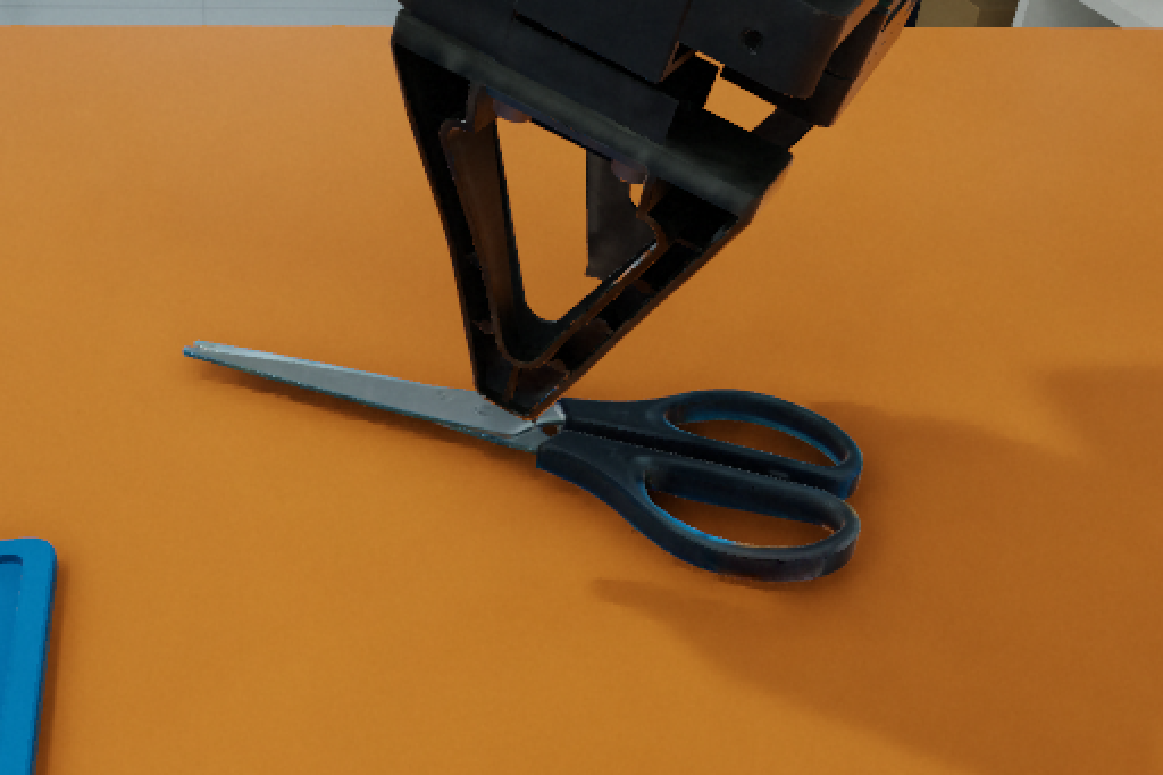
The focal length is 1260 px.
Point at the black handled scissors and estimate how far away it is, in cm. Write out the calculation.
Position in the image: (630, 460)
Endpoints: (186, 345), (855, 512)
Span in pixels = sqrt((855 - 186)^2 + (512 - 345)^2) = 690 px
Physical span ≈ 16.4 cm
Depth = focal length * physical span / span in pixels = 1260 * 16.4 / 690 = 29.9 cm
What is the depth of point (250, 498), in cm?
27.4
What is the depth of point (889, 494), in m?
0.299
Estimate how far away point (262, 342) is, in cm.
32.2
